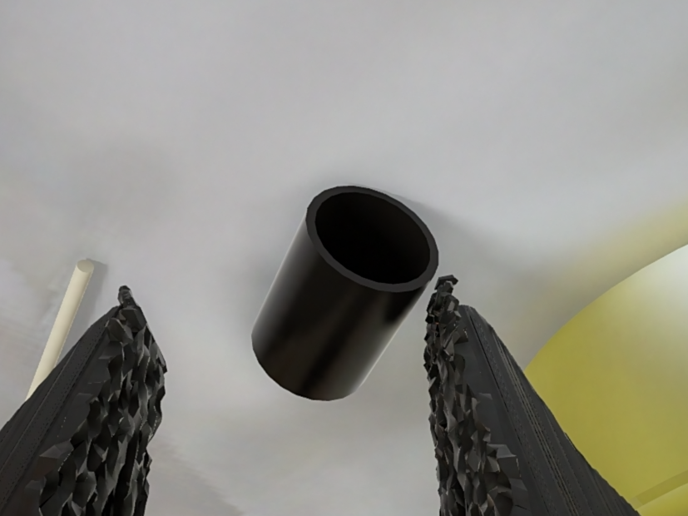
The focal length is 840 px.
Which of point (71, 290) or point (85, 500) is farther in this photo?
point (71, 290)

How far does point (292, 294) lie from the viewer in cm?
10.6

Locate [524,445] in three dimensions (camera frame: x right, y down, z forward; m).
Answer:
(0.017, 0.017, 0.078)

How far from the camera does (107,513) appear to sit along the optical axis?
0.312ft

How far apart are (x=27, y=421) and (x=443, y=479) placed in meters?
0.05

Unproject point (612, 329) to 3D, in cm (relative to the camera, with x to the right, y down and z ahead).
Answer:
(3.9, 1.0, 12.3)

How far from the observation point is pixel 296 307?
10.6 centimetres

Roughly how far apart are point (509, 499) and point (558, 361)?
0.06 metres

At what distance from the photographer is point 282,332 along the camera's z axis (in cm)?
11.0

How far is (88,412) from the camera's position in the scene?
81 millimetres

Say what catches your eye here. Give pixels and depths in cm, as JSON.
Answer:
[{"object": "black cap", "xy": [355, 283], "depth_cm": 9.9}, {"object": "cream-white rod", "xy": [76, 285], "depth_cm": 12.0}]

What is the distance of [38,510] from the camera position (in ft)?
0.23

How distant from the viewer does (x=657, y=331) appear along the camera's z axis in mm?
117

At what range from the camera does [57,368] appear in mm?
90

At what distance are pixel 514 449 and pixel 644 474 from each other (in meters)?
0.04

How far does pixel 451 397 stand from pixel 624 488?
0.108ft

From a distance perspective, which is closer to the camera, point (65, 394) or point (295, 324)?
point (65, 394)
